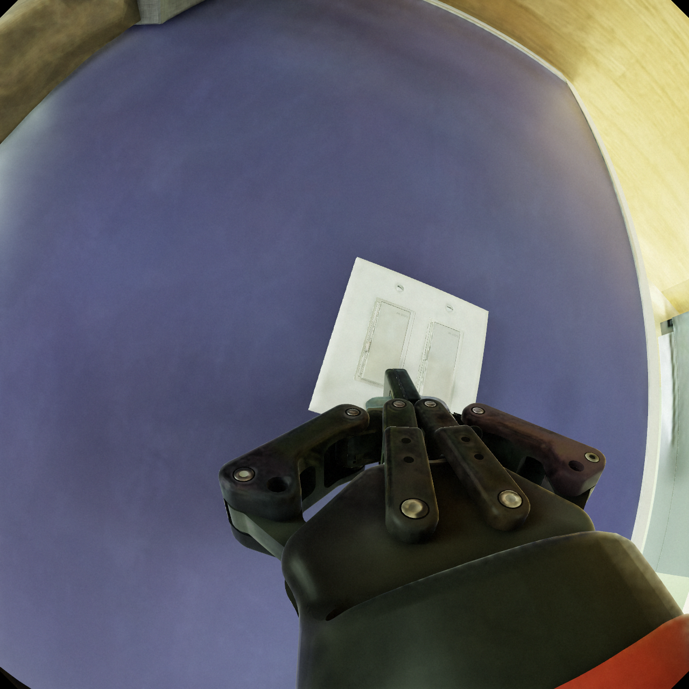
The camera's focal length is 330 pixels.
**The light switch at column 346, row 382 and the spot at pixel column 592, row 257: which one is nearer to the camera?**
light switch at column 346, row 382

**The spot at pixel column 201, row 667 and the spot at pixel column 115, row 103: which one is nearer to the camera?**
spot at pixel column 201, row 667

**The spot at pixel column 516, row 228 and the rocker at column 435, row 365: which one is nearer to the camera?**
rocker at column 435, row 365

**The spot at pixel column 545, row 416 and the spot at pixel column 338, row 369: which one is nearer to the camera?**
spot at pixel column 338, row 369

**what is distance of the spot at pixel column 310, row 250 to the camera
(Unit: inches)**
9.9

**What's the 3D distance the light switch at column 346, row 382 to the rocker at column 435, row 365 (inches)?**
2.8

